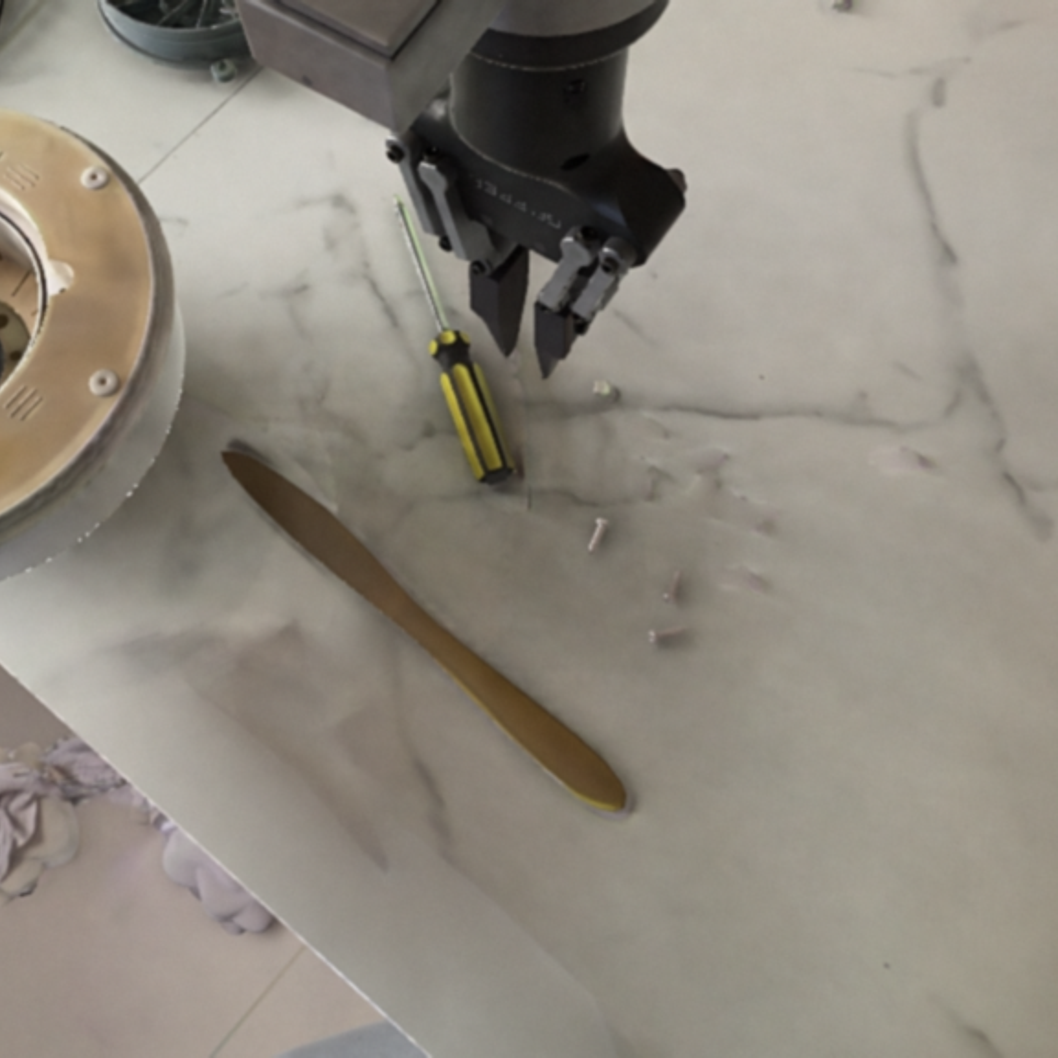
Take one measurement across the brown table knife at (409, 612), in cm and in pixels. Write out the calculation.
True span ≈ 21.6 cm
Edges: (233, 451), (621, 808)
Span in the image = √((621 − 233)² + (808 − 451)²) = 527 px
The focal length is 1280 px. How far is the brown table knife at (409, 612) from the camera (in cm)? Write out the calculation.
Depth = focal length × true span / span in the image = 1280 × 21.6 / 527 = 52.5 cm
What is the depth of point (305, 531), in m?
0.523
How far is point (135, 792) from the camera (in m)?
1.405
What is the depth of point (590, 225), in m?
0.381
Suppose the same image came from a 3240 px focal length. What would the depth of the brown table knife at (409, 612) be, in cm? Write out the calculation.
Depth = focal length × true span / span in the image = 3240 × 21.6 / 527 = 132.8 cm
